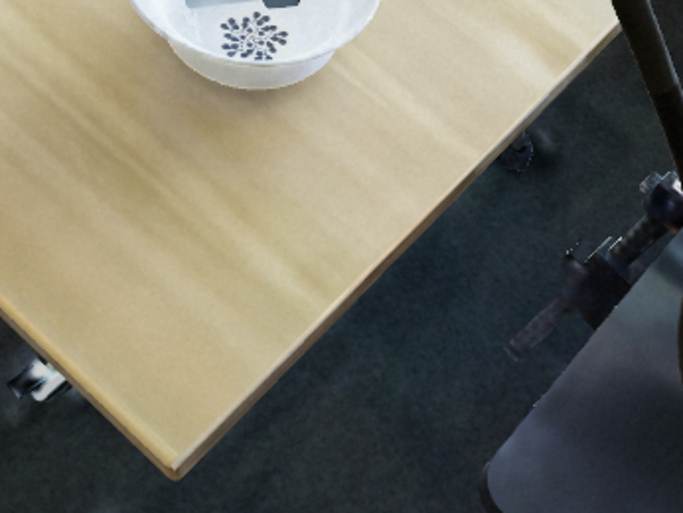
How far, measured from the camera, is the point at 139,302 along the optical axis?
0.466 meters

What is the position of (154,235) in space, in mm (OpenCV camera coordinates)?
(-101, -12, 485)

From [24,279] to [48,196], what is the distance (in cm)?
5.0

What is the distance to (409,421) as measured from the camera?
1215 mm

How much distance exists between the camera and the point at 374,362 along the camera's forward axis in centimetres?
124.9

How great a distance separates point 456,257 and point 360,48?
80.9 centimetres

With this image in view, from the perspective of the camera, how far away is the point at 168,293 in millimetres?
470

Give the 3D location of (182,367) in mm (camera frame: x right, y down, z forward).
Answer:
(-79, 55, 452)

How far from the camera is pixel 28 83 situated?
1.713 ft

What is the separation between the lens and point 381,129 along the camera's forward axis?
533 millimetres

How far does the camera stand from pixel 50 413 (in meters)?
1.177

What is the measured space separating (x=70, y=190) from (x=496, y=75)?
273mm

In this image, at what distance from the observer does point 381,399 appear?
4.020ft

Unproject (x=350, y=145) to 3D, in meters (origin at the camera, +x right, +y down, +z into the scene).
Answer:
(0.006, -0.068, 0.525)

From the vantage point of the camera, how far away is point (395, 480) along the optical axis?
1.176 m

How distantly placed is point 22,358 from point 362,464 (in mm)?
472
